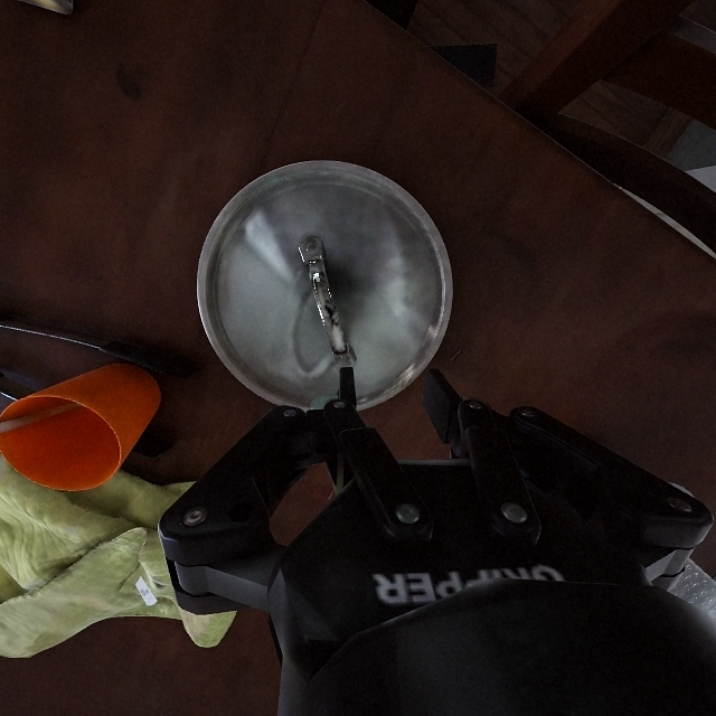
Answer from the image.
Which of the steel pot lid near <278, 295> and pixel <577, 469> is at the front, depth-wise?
Pixel <577, 469> is closest.
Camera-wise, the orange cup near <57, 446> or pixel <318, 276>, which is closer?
Closer: pixel <318, 276>
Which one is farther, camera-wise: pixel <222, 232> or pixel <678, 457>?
Pixel <678, 457> sits farther back.
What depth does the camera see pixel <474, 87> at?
24 cm from the camera.
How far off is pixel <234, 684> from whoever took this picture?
46 cm, roughly.
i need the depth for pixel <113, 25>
The camera is 21 cm from pixel <113, 25>.
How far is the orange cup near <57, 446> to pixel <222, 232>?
About 21 cm apart.
